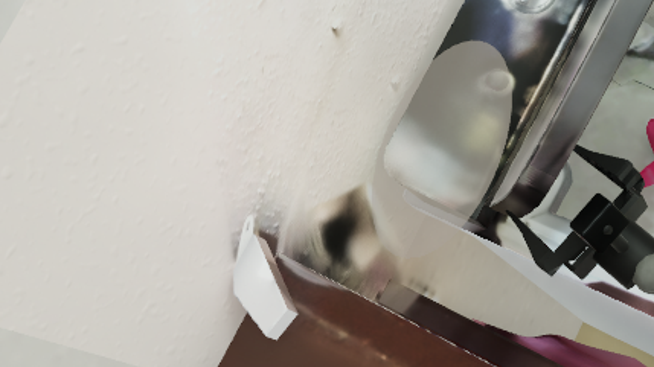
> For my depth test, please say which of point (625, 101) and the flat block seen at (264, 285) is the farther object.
point (625, 101)
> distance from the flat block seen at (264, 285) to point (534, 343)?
14in
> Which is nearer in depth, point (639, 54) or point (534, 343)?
point (534, 343)
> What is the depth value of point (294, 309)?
42in
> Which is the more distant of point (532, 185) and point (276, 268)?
point (276, 268)
